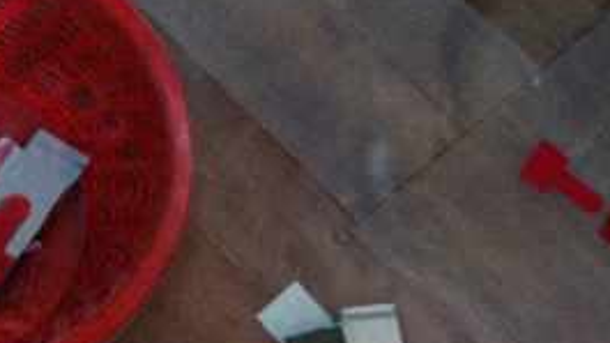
(1) From this vantage point, how far off is the red plastic basket seen at (79,265)? Use a full sentence.
Solution: The depth of the red plastic basket seen at (79,265) is 46.0cm.
(2) Could you estimate how far pixel (275,189) is from the camera? Use a full sentence.
Solution: The depth of pixel (275,189) is 50.3cm.
(3) Determine whether pixel (120,256) is positioned farther from the camera than pixel (532,178).
Solution: no
(4) Which is farther away in this picture, pixel (95,19) or pixel (217,88)? Use a full sentence.
Solution: Comparing how far pixel (95,19) and pixel (217,88) are from the camera, the farther is pixel (217,88).
(5) i need the depth for pixel (295,277)
Use a full sentence.
Solution: Pixel (295,277) has a depth from the camera of 49.0cm.
(6) What distance is pixel (199,143) from the camera at? Use a full sentence.
Solution: The distance from the camera to pixel (199,143) comes out to 50.3cm.
(7) how far is it the red plastic basket seen at (79,265) to pixel (120,256)
Use a full sentence.
Solution: The distance from the red plastic basket seen at (79,265) to pixel (120,256) is 3.8cm.
